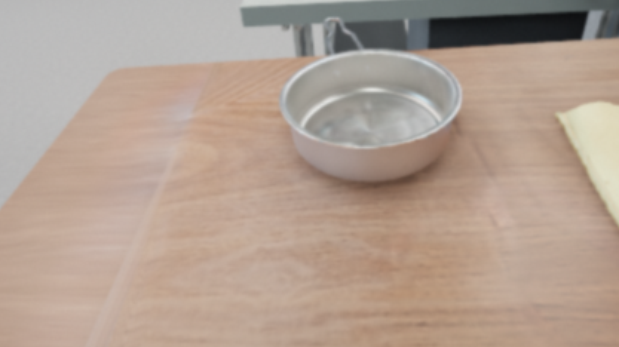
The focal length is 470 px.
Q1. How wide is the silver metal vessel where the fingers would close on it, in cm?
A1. 9.7

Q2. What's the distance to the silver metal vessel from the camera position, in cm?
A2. 27.6

